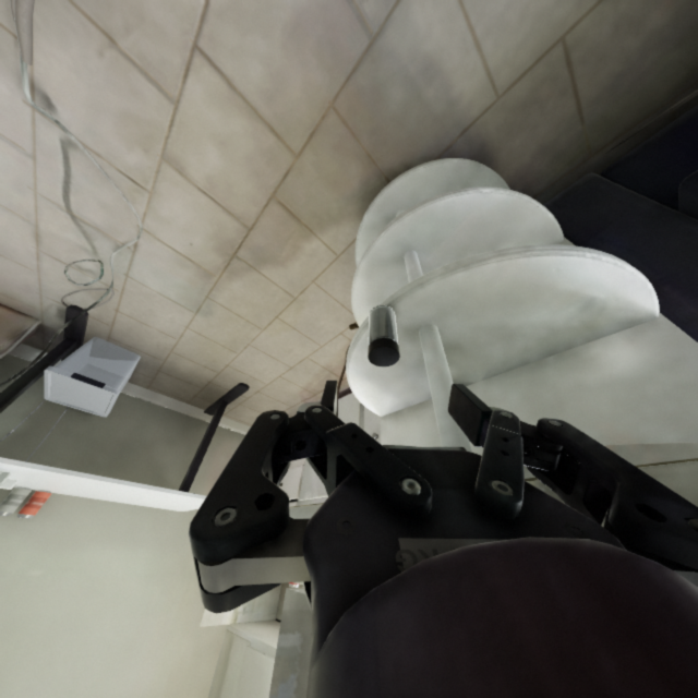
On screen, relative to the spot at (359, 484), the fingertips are higher.
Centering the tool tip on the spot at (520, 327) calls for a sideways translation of 0.25 m right.
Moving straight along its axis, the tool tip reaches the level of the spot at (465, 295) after 0.20 m.
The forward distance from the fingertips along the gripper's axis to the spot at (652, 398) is 0.14 m.
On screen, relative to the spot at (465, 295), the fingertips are lower.
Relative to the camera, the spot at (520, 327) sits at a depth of 0.39 m.
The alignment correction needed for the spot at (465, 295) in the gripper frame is 0.14 m right and 0.06 m up.
